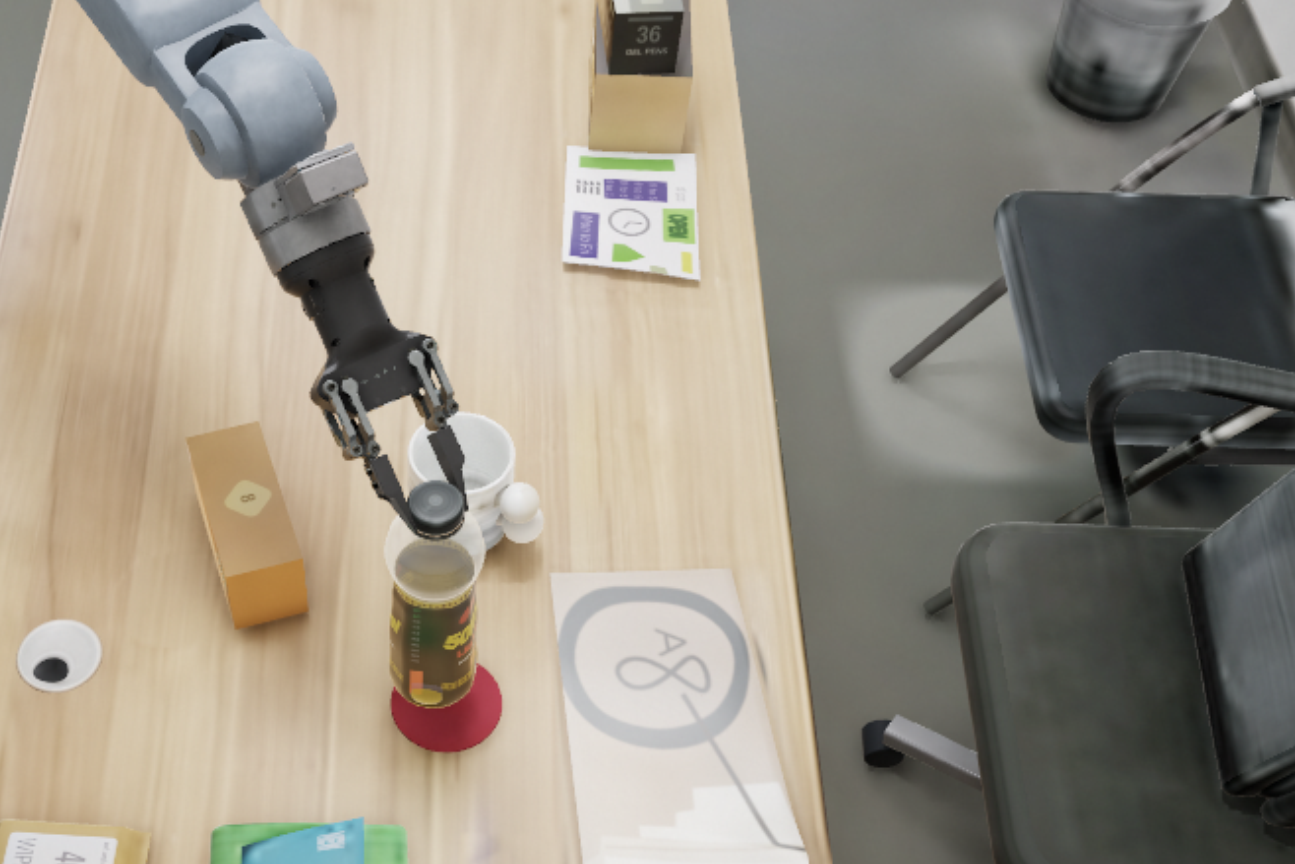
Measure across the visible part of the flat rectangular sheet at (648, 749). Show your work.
Real size ~ 16.6 cm
Endpoints: (571, 758), (773, 735)
Size in pixels = sqrt((773 - 571)**2 + (758 - 735)**2) = 203 px
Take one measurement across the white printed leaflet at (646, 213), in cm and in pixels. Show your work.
Real size ~ 13.3 cm
Endpoints: (565, 208), (696, 217)
Size in pixels = sqrt((696 - 565)**2 + (217 - 208)**2) = 131 px
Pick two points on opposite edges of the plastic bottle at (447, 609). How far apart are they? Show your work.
Real size ~ 6.5 cm
Endpoints: (392, 613), (478, 608)
Size in pixels = sqrt((478 - 392)**2 + (613 - 608)**2) = 86 px
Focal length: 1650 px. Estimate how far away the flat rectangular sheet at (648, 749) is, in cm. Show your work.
Depth = focal length * real size / size in pixels = 1650 * 16.6 / 203 = 134.9 cm
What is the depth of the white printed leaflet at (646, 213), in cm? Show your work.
Depth = focal length * real size / size in pixels = 1650 * 13.3 / 131 = 167.5 cm
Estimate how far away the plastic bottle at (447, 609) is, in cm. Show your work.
Depth = focal length * real size / size in pixels = 1650 * 6.5 / 86 = 124.7 cm
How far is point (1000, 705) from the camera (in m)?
1.745
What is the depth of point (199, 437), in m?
1.418
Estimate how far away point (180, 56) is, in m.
1.113
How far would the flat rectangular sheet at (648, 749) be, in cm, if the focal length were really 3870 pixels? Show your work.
Depth = focal length * real size / size in pixels = 3870 * 16.6 / 203 = 316.5 cm
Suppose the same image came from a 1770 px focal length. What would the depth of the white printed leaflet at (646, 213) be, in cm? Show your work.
Depth = focal length * real size / size in pixels = 1770 * 13.3 / 131 = 179.7 cm
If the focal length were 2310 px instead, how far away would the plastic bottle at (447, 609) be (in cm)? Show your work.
Depth = focal length * real size / size in pixels = 2310 * 6.5 / 86 = 174.6 cm
